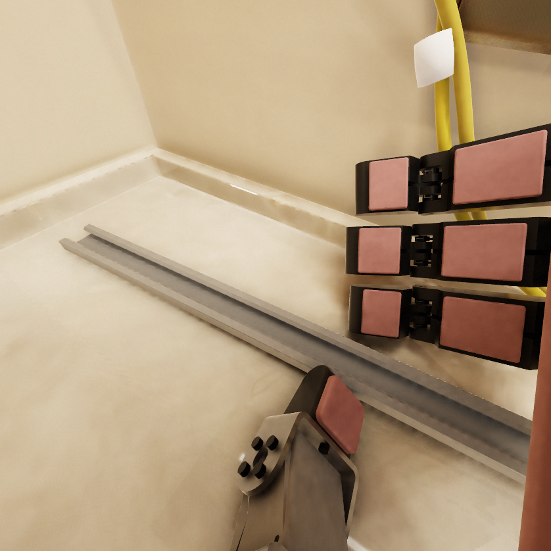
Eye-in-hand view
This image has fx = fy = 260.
In the real scene, the long grey trunking cover @ (475, 417) and the point at (404, 330) are separated by 47 mm, point to point.
The extra depth of the point at (324, 237) over the long grey trunking cover @ (475, 417) is 97 mm.
Of the two, the point at (404, 330) and the point at (486, 156), the one nearest the camera is the point at (486, 156).
From the look of it, the point at (474, 209) is 112 mm from the camera.
Looking through the camera, the point at (200, 500) is about 103 mm away.
